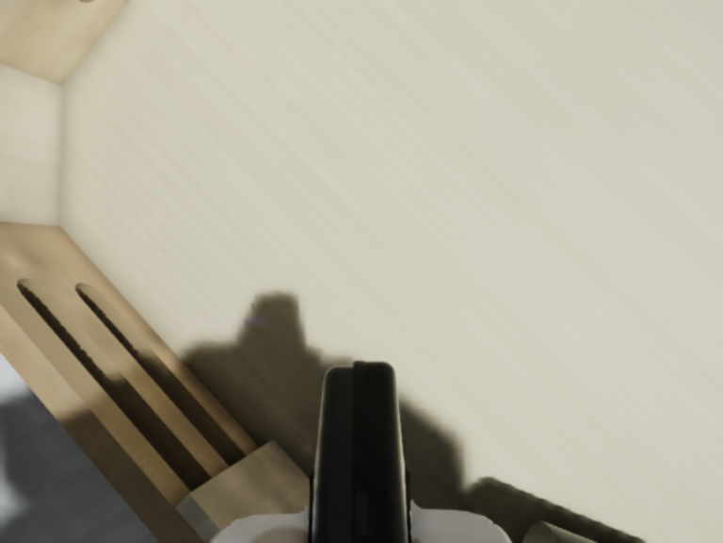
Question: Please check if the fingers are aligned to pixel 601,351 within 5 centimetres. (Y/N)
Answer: N

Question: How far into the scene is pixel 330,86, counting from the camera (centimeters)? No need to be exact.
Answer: It's 20 centimetres away.

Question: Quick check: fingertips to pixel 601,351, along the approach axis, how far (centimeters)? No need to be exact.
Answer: Approx. 6 centimetres.

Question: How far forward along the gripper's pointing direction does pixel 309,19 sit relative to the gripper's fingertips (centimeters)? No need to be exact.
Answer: About 12 centimetres.

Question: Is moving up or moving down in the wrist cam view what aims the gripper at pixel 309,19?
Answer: Up, in the image.

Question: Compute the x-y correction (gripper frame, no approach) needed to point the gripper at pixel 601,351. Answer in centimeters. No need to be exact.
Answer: Move the gripper 6 centimetres right and 3 centimetres down.

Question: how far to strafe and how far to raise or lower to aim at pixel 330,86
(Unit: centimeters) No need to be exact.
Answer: Approximately 1 centimetre left and 2 centimetres up.

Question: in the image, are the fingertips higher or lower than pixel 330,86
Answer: The fingertips are lower in the image.

